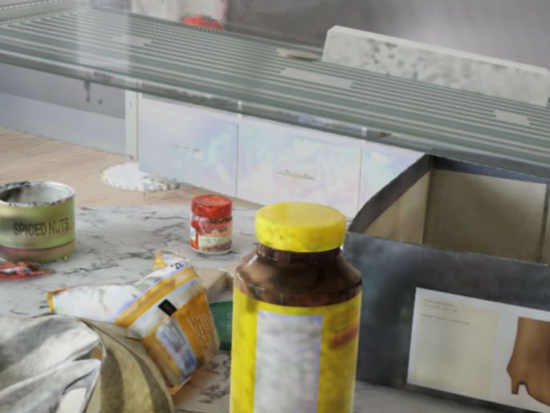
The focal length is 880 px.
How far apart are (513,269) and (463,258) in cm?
3.4

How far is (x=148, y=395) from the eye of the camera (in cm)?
57.6

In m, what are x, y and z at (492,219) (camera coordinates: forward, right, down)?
(0.912, 0.224, 0.014)

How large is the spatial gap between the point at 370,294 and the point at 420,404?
0.287 feet

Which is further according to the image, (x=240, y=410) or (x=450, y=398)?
(x=450, y=398)

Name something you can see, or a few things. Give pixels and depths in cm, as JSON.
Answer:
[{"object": "green cylindrical container", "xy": [18, 231], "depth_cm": 86.5}, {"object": "yellow lidded brown jar", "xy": [295, 310], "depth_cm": 51.6}, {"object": "red lidded small jar", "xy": [204, 239], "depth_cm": 92.0}]

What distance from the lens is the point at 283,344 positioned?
0.523 m

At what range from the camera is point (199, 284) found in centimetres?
65.6

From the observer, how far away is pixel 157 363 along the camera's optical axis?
2.042 ft

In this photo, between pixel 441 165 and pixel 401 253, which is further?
pixel 441 165

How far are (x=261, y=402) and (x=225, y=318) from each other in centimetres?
22.2

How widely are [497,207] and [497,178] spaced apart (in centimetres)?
3.0

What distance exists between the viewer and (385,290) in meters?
0.645

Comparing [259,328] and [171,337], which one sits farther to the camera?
[171,337]

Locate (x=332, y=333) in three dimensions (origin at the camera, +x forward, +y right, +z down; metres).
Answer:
(0.526, 0.034, 0.076)

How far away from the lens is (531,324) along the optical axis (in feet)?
2.002

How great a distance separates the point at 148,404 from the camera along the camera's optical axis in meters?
0.575

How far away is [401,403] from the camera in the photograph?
64.6 cm
